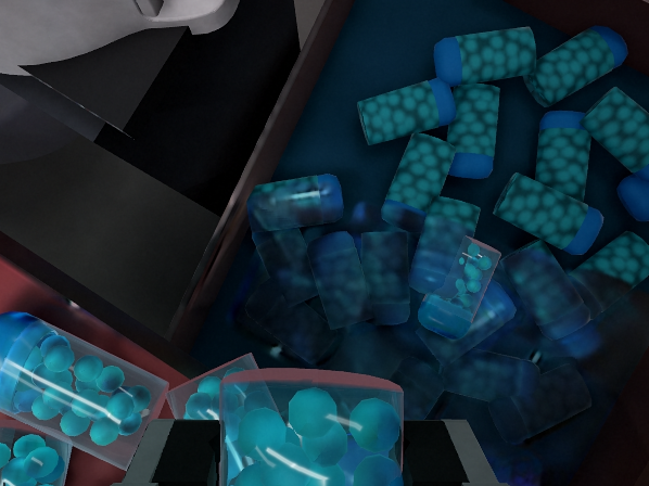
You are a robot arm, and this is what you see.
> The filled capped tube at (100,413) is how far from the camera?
Roughly 15.1 cm.
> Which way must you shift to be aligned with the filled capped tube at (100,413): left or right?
Left.
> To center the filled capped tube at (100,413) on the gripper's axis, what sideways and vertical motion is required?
Left: 7.1 cm, then down: 3.4 cm.
